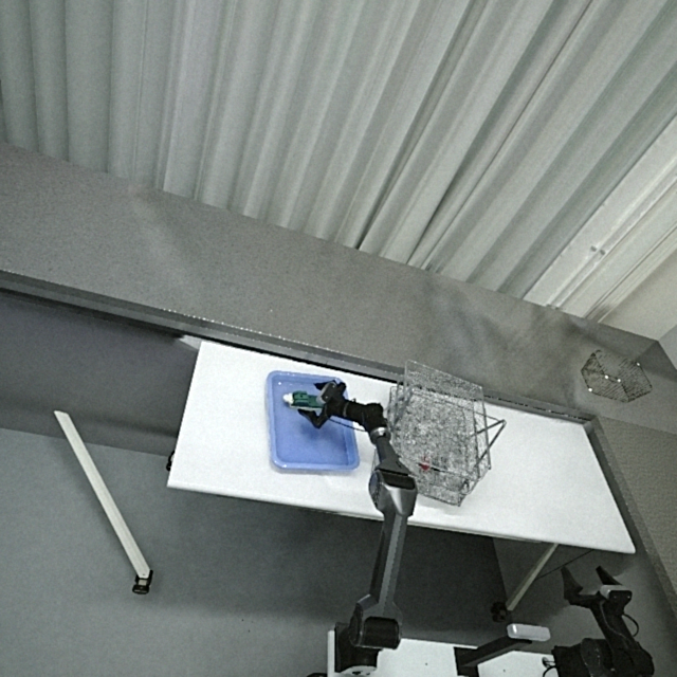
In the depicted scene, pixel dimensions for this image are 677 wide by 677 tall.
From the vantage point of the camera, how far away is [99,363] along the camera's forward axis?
5.425ft

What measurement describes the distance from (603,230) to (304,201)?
4.014 ft

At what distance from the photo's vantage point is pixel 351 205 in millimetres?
1923

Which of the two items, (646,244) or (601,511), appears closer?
(601,511)

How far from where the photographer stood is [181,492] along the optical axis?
2003 mm

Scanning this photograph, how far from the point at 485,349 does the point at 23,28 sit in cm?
183.8

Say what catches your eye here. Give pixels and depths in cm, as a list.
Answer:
- silver mesh rack [400,415]: 137.9 cm

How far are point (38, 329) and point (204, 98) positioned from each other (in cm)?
91.0

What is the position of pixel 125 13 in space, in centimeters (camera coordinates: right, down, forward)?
(-62.7, -95.7, 145.6)

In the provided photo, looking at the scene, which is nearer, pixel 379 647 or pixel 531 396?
pixel 379 647

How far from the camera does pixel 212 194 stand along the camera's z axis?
1875 mm

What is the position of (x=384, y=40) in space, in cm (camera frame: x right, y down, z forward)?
(14.0, -90.9, 151.0)

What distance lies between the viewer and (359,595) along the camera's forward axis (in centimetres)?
197.9

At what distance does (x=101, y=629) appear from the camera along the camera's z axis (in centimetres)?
161.4

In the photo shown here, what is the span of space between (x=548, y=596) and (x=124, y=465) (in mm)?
1779

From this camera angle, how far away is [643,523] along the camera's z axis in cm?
156.6

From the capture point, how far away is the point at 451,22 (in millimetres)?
1466
